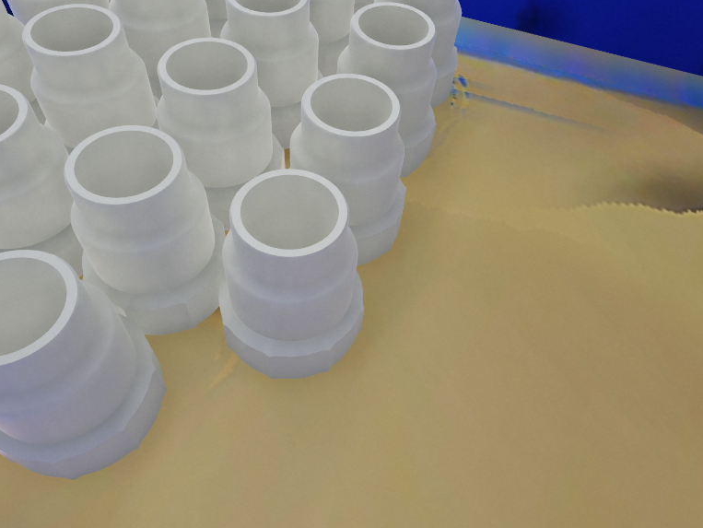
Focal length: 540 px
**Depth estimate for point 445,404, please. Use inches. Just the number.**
6.6

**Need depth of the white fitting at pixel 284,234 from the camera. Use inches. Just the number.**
6.3

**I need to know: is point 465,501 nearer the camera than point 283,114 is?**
yes

